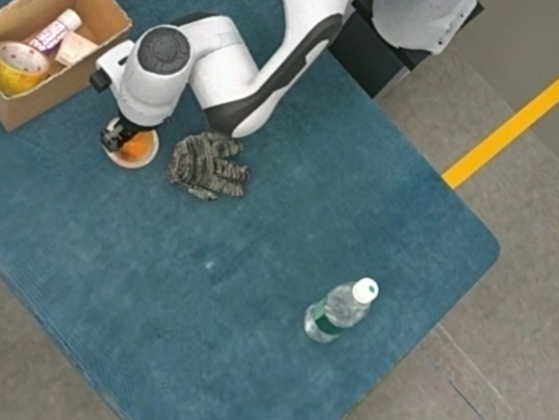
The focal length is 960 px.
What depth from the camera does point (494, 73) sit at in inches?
108.61

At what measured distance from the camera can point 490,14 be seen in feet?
9.223

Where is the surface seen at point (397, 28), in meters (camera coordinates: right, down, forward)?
(0.214, -0.329, 1.747)

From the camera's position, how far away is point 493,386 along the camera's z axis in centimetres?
249.8

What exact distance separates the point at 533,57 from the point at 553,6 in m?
0.194

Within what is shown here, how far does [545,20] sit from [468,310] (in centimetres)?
93.1

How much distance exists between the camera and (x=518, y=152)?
2.708m

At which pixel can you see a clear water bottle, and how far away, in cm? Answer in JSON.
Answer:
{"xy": [323, 318], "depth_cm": 151.7}

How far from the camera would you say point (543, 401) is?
2.524 metres

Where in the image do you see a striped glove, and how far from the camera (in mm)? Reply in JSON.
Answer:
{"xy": [194, 161], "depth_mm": 1603}

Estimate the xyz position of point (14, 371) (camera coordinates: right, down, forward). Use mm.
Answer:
(-603, 366, 2186)

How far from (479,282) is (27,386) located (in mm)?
1181

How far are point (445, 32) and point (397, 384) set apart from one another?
985 mm

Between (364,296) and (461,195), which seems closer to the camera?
(364,296)

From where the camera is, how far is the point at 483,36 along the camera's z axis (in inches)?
109.54

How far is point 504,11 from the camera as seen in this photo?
282.6 cm

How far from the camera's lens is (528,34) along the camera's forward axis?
2.827 metres
